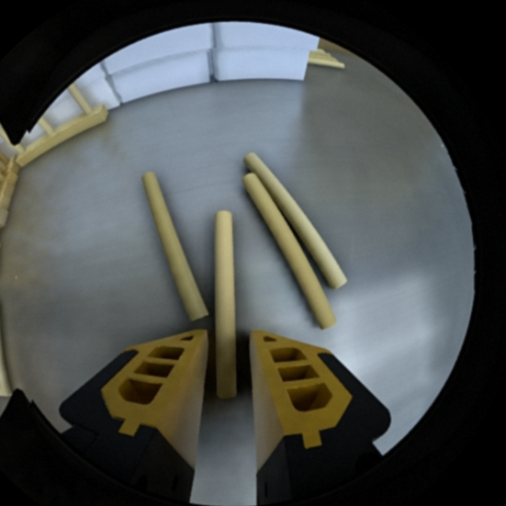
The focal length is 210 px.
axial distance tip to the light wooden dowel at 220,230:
0.03m
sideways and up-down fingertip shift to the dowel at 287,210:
0.03m to the right, then 0.05m up
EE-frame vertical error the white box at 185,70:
0.18m up
